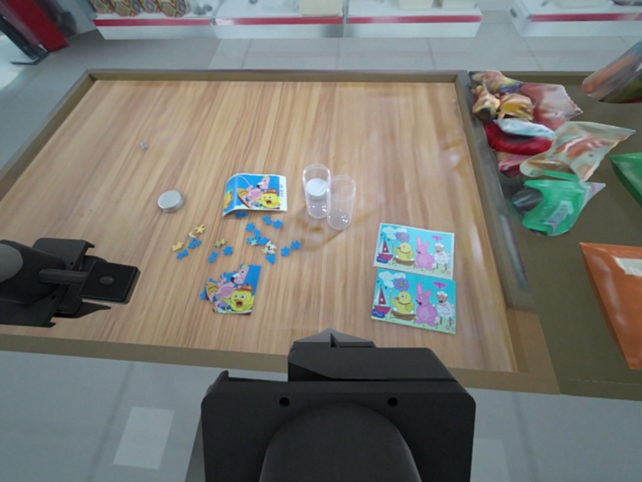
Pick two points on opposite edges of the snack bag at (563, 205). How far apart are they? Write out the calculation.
Actual span ≈ 11.4 cm
Endpoints: (563, 232), (564, 180)
Span in pixels = √((564 - 563)² + (232 - 180)²) = 52 px
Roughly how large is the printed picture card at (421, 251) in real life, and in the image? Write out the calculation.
Actual span ≈ 15.7 cm
Endpoints: (376, 244), (453, 256)
Span in pixels = √((453 - 376)² + (256 - 244)²) = 78 px
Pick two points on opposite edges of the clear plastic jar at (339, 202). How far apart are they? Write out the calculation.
Actual span ≈ 5.2 cm
Endpoints: (326, 202), (354, 202)
Span in pixels = 354 - 326 = 28 px
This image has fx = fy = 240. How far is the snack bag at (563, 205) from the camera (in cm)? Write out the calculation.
Distance = focal length × actual span / span in pixels = 240 × 11.4 / 52 = 52.6 cm
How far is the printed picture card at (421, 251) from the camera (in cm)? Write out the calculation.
Distance = focal length × actual span / span in pixels = 240 × 15.7 / 78 = 48.3 cm
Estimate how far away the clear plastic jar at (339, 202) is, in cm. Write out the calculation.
Distance = focal length × actual span / span in pixels = 240 × 5.2 / 28 = 44.6 cm
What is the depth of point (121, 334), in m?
0.445
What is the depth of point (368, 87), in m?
0.748
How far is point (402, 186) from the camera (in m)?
0.574
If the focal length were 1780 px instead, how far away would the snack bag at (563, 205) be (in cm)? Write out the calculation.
Distance = focal length × actual span / span in pixels = 1780 × 11.4 / 52 = 390.2 cm
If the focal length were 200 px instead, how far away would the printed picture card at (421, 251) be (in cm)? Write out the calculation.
Distance = focal length × actual span / span in pixels = 200 × 15.7 / 78 = 40.3 cm
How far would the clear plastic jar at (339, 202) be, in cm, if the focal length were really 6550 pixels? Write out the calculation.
Distance = focal length × actual span / span in pixels = 6550 × 5.2 / 28 = 1216.4 cm
